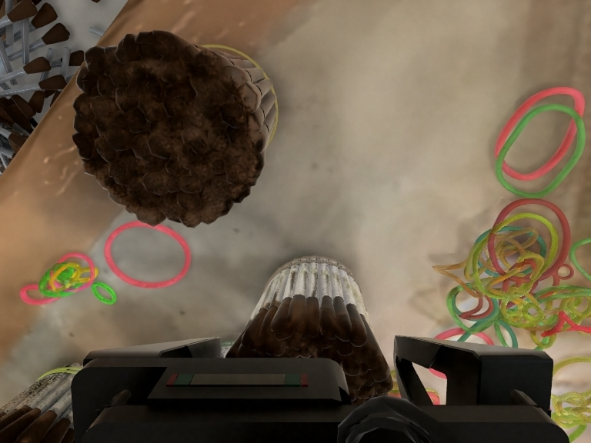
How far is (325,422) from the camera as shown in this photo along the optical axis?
0.08m

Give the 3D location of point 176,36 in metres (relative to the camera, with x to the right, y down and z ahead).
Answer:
(-0.035, -0.055, 0.118)

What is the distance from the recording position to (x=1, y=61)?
1.065ft

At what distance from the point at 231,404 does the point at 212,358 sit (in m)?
0.02

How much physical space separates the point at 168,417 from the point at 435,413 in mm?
57

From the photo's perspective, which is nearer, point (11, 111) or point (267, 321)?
point (267, 321)

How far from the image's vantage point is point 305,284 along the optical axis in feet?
0.59

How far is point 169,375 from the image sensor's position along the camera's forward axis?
0.10 m

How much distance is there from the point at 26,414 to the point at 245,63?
7.55 inches

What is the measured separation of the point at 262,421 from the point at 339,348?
7.6cm

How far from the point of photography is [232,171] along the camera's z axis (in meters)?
0.13

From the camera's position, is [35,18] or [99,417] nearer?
[99,417]

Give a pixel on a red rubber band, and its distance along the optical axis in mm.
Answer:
[175,235], 199 mm

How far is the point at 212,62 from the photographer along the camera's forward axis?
0.12 meters

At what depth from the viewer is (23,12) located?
0.29m

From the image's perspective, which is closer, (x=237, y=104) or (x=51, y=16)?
(x=237, y=104)

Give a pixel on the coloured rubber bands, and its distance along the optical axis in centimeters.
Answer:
(508, 316), 20.6 centimeters

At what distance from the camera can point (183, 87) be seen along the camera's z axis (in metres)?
0.12

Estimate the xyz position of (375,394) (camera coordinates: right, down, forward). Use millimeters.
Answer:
(33, 73, 167)
